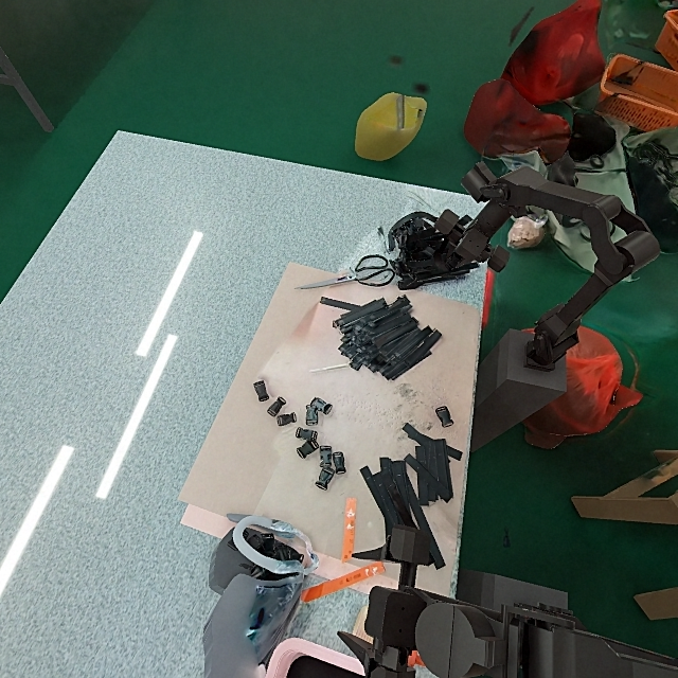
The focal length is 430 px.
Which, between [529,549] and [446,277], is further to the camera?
[529,549]

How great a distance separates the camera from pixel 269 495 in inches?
34.98

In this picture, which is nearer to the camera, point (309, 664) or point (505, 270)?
point (309, 664)

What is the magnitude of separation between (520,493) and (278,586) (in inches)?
45.94

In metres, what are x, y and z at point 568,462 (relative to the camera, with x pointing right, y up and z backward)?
(0.896, -0.482, -1.660)

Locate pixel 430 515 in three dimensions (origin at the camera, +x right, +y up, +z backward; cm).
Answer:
(19.0, -36.5, -87.9)

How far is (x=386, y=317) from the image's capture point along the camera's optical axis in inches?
41.74

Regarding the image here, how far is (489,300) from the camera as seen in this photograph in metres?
1.977

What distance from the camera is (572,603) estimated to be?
1454 millimetres

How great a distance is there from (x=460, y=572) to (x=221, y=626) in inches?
23.64

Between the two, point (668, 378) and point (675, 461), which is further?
point (668, 378)

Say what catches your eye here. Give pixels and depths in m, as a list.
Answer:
- wooden stool (612,503): 1.408 m
- work mat (285,357): 1.028 m

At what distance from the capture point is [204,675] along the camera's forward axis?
2.407 feet

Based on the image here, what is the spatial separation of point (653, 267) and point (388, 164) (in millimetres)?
1429

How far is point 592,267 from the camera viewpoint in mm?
2047

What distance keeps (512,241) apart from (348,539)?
5.712 ft

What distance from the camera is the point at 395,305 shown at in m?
1.080

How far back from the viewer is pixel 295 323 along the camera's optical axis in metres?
1.068
